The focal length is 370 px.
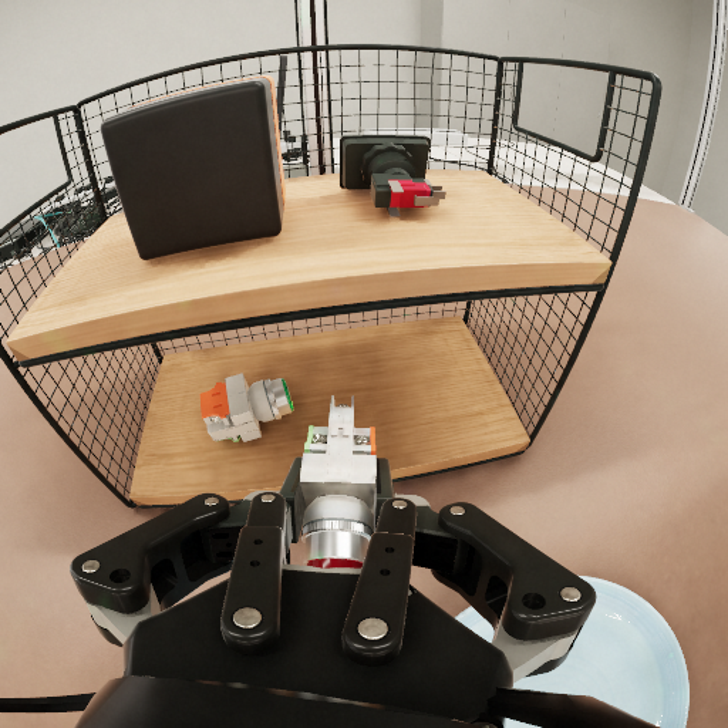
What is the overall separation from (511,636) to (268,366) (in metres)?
0.274

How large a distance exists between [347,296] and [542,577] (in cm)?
11.3

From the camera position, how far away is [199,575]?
101 millimetres

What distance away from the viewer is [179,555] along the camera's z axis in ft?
0.303

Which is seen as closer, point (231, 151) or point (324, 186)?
point (231, 151)

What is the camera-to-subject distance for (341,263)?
0.139 meters

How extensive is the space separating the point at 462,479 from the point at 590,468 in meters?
0.106

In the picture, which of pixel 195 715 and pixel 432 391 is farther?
pixel 432 391

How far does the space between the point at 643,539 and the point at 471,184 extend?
0.281 meters

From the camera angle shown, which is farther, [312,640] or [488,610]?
[488,610]

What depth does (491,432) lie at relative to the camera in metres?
0.252

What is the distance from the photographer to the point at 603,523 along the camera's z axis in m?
0.209

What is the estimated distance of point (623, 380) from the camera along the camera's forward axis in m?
0.307

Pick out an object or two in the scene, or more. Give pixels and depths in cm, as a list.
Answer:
- black wire shelf (444, 417): 26.4 cm
- switch (390, 154): 17.5 cm

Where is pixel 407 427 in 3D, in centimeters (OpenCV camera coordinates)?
(3.1, 4.5, 25.9)

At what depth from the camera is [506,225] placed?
170 mm

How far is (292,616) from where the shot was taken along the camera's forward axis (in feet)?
0.224

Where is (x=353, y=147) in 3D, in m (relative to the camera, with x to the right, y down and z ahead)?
(-0.006, -0.118, 0.178)
